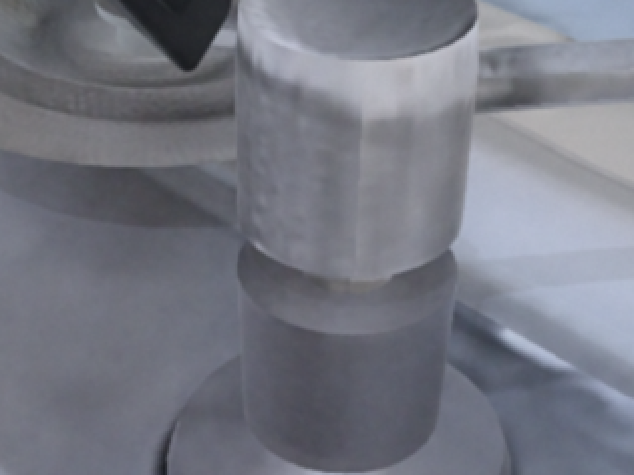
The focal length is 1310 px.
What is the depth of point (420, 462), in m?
0.146
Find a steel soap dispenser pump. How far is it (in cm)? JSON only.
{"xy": [326, 426], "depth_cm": 13.9}
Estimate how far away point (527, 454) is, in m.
0.165
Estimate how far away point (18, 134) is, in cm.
18.3
